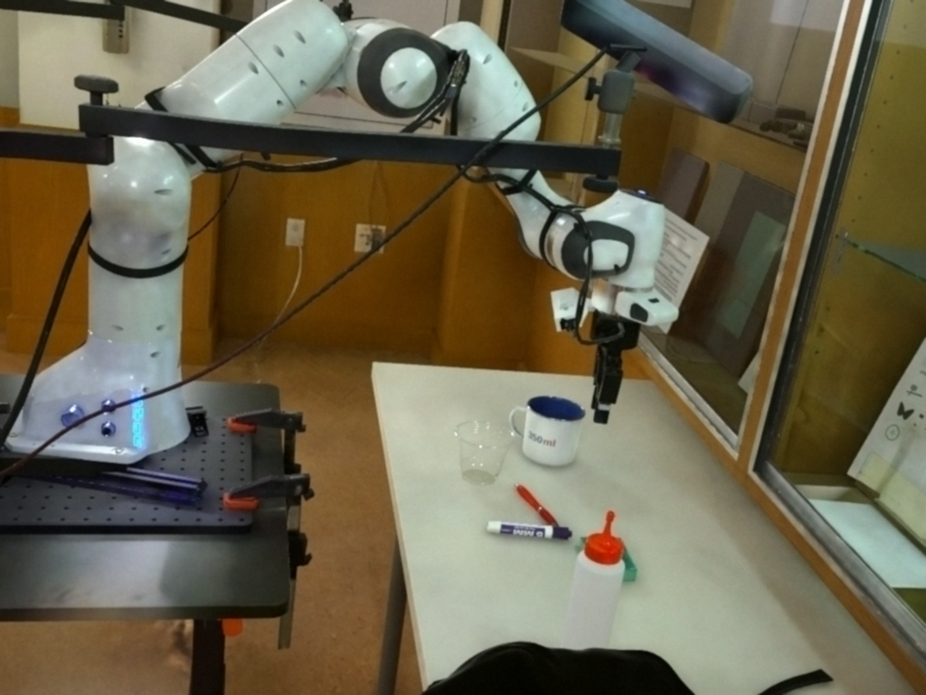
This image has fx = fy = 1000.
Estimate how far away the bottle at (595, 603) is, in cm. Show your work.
Real size ≈ 5.3 cm
Endpoints: (568, 598), (616, 608)
Apparent size = √((616 − 568)² + (608 − 598)²) = 49 px
Distance = focal length × real size ÷ apparent size = 1000 × 5.3 ÷ 49 = 108.2 cm
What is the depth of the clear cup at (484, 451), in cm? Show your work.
Real size ≈ 10.6 cm
Endpoints: (484, 421), (484, 485)
Apparent size = 485 − 421 = 64 px
Distance = focal length × real size ÷ apparent size = 1000 × 10.6 ÷ 64 = 165.6 cm
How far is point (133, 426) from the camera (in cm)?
122.7
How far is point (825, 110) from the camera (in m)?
1.342
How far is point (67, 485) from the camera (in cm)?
123.4
